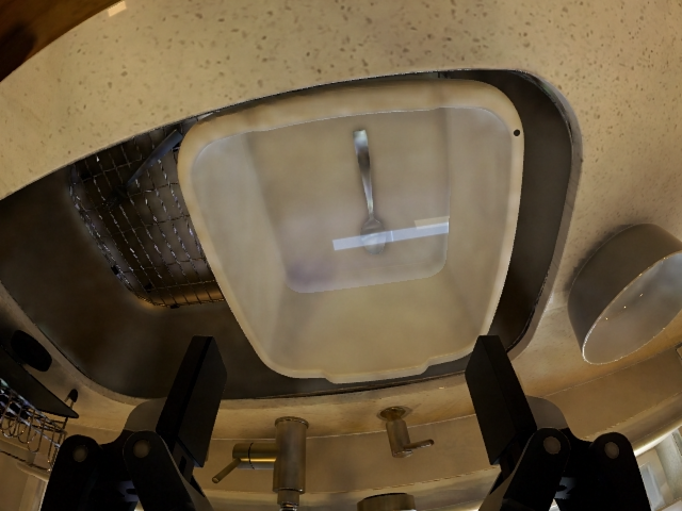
the metal sink grid seen at (82,178)–the plastic dish tub seen at (339,226) distance (cm): 43.4
nearest pick (the grey bowl seen at (600,298), the plastic dish tub seen at (339,226)): grey bowl
the black oval disc seen at (27,351) z distance from camera (cm): 34.8
sensor-to-metal sink grid seen at (82,178) distance (cm): 44.4
the fork seen at (156,155) camera distance (cm): 42.8
est. distance the grey bowl seen at (600,298) to the dish rack seen at (13,378) (cm): 79.6
3D distance between the point at (602,203) and the point at (577,192) (cm): 4.0
distance to the kitchen faucet seen at (242,464) minus distance to the point at (602,203) (cm): 17.9
